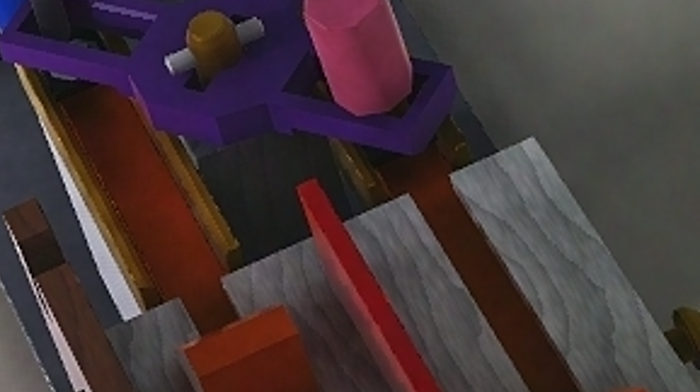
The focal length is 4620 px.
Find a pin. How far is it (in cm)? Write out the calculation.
Pixel: (347, 56)
Edge pixels: (320, 62), (399, 33)
Size in pixels = sqrt((399 - 320)^2 + (62 - 33)^2) = 84 px
Actual size: about 1.6 cm
Distance from the camera = focal length * actual size / size in pixels = 4620 * 1.6 / 84 = 88.0 cm
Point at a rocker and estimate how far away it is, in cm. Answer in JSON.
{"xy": [233, 98], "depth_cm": 89.6}
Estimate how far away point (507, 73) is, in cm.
101.8
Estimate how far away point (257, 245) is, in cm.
91.8
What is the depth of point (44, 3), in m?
0.923
